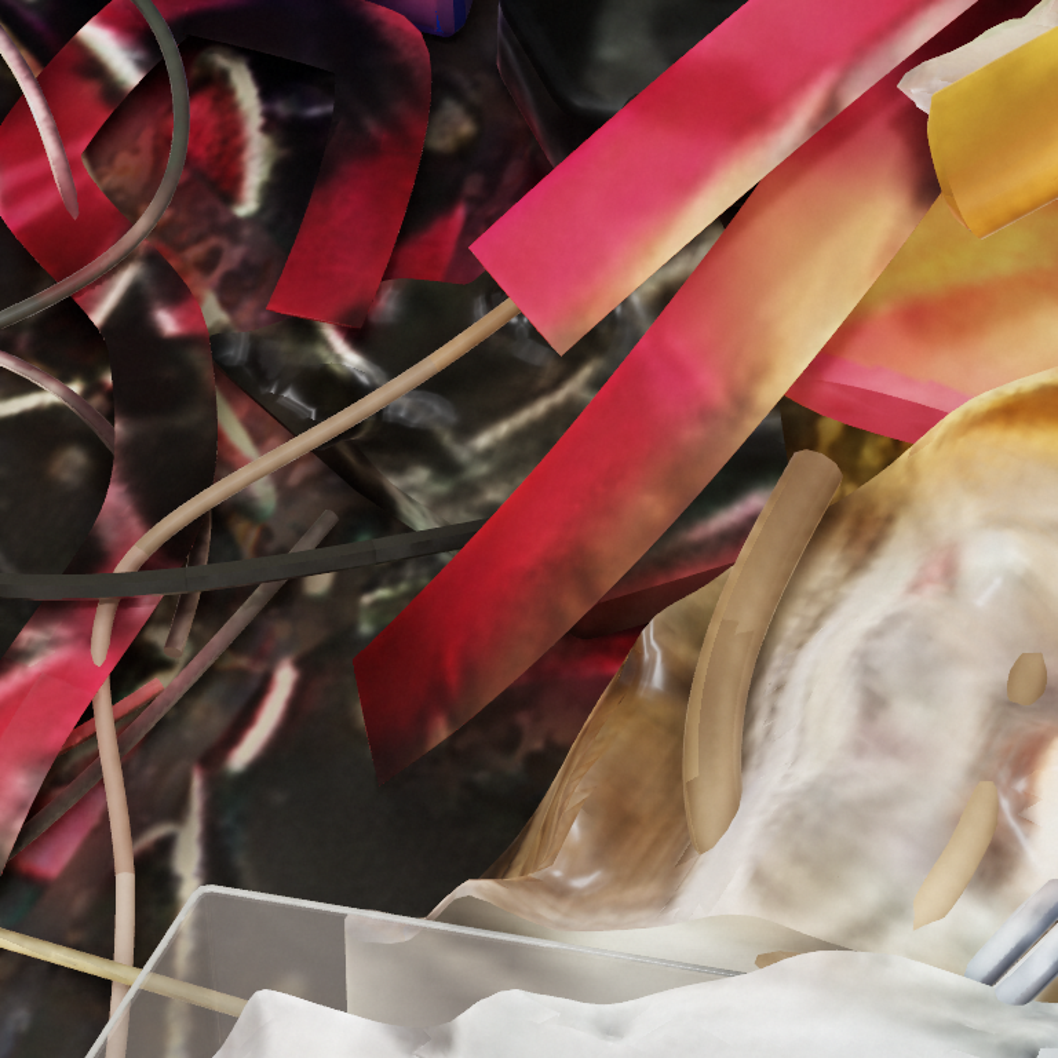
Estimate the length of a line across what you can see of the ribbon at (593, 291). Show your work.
Actual size ≈ 5.8 cm
Endpoints: (504, 213), (753, 431)
Size in pixels = √((753 − 504)² + (431 − 213)²) = 331 px
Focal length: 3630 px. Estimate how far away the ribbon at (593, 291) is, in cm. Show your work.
Distance = focal length × actual size ÷ size in pixels = 3630 × 5.8 ÷ 331 = 63.6 cm
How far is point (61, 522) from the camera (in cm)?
70.9
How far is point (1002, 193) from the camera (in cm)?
58.4
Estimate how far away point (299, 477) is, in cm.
71.7
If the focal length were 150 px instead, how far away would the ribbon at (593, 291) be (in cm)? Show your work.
Distance = focal length × actual size ÷ size in pixels = 150 × 5.8 ÷ 331 = 2.6 cm
